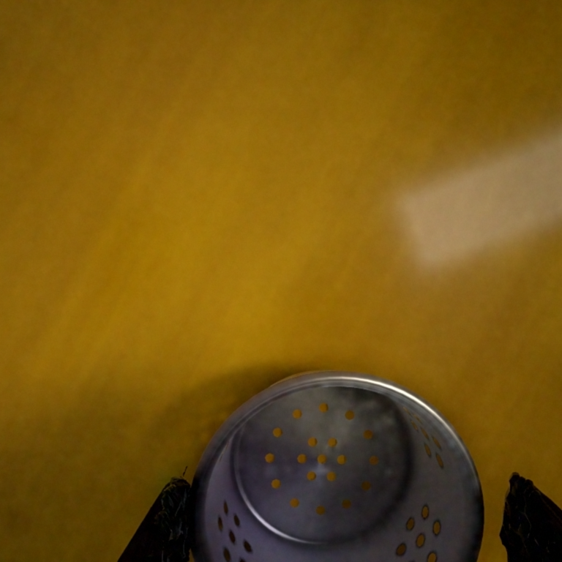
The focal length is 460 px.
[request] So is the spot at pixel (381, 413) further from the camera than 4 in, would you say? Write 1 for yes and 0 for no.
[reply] 1
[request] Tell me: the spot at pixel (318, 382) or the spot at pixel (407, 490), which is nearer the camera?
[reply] The spot at pixel (318, 382)
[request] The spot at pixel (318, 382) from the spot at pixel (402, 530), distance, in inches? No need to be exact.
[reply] Roughly 3 in
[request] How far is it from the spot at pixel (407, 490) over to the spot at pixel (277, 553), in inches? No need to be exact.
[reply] Roughly 2 in
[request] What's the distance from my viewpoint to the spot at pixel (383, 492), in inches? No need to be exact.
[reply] Roughly 6 in
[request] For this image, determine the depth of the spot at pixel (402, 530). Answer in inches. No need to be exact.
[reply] Roughly 6 in
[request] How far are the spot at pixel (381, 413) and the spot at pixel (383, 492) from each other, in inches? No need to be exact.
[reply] Roughly 1 in
